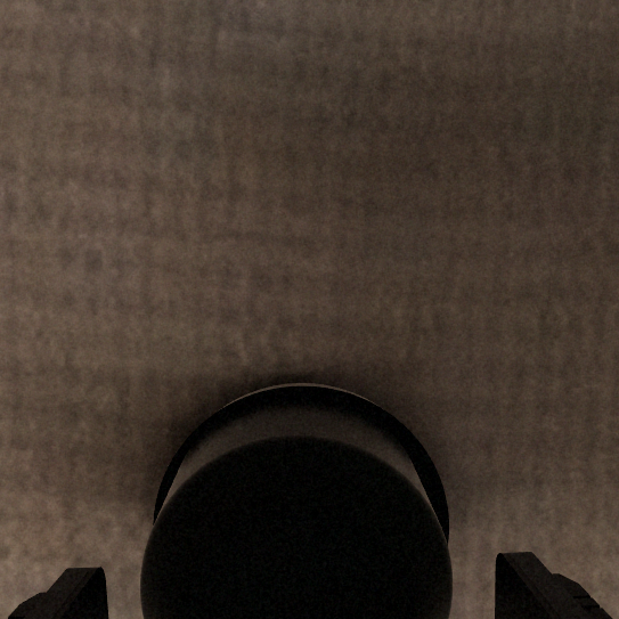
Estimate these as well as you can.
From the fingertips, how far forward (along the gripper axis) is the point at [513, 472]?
Approx. 5.1 cm.

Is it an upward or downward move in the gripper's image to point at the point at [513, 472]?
Up, in the image.

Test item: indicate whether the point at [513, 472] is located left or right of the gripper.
The point at [513, 472]? right.

